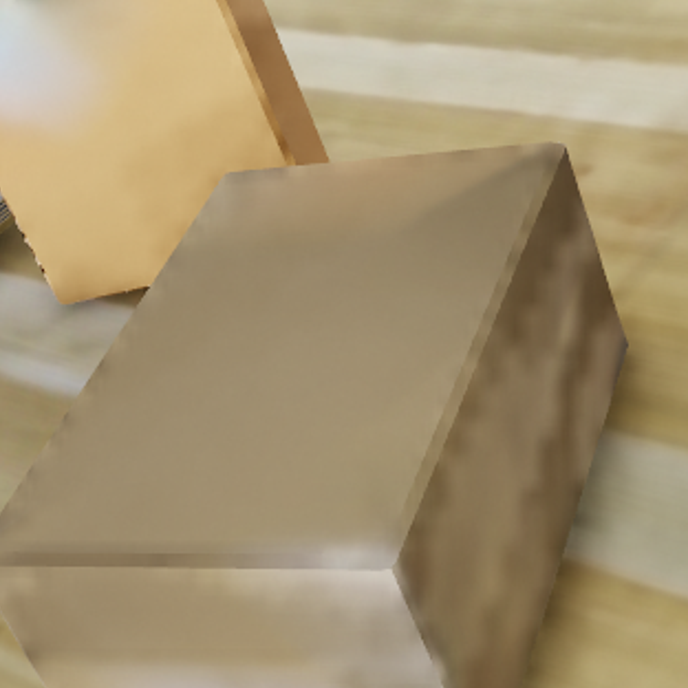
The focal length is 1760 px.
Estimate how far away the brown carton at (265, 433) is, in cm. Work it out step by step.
Real span ≈ 14.7 cm
Endpoints: (90, 379), (570, 529)
Span in the image = √((570 − 90)² + (529 − 379)²) = 503 px
Depth = focal length × real span ÷ span in the image = 1760 × 14.7 ÷ 503 = 51.4 cm
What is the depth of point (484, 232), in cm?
51.9
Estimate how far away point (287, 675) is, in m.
0.45
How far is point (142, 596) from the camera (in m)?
0.45
